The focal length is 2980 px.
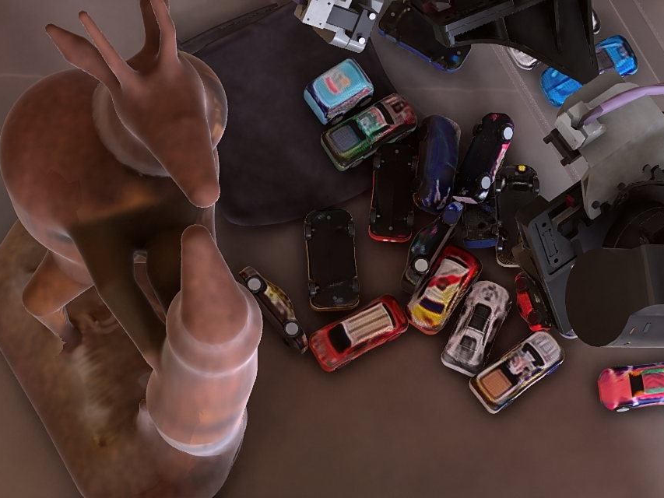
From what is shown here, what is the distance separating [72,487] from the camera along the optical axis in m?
1.995

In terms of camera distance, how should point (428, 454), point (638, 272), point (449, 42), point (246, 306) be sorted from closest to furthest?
1. point (246, 306)
2. point (638, 272)
3. point (449, 42)
4. point (428, 454)

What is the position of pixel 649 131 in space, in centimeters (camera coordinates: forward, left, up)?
(176.3, -18.8, 6.9)

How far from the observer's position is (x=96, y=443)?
193.5 cm

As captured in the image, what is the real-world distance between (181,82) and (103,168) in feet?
0.415

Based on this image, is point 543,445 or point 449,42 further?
point 543,445

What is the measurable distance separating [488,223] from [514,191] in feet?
0.098

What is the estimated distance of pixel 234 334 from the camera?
5.116ft

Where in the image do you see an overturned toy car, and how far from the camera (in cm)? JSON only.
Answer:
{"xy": [391, 164], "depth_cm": 204.8}

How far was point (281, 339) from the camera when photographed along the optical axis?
2.030 meters

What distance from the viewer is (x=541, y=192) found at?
2.067 metres

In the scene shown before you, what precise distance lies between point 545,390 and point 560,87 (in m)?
0.214

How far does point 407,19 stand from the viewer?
207.7cm

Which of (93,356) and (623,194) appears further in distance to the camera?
(93,356)

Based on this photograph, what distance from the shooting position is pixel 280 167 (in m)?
2.057

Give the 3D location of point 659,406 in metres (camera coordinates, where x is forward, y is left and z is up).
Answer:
(2.028, -0.223, -0.107)

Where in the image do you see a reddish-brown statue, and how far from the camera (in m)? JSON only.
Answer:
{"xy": [86, 140], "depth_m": 1.707}

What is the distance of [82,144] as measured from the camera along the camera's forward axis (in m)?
1.708

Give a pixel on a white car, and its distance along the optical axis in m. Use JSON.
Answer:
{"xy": [476, 333], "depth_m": 2.017}

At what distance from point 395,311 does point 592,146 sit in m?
0.308
